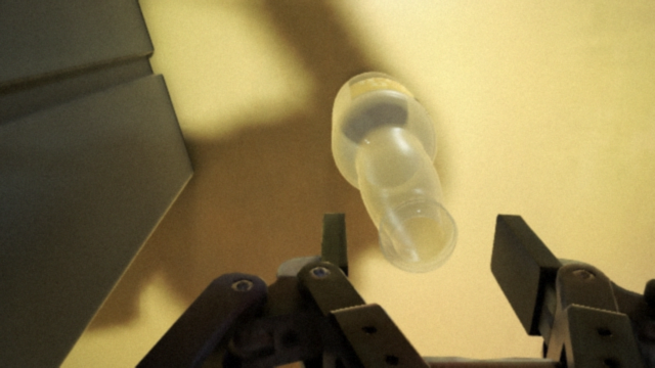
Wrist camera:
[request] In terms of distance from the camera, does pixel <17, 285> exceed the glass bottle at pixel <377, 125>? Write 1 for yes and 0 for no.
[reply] 0
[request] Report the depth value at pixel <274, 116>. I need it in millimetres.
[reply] 394 mm
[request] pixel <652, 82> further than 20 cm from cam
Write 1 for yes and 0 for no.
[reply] 1
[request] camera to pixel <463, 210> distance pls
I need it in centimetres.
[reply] 41.8 cm
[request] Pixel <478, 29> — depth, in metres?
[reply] 0.370 m
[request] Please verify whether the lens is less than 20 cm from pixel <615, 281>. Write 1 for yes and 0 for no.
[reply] 0
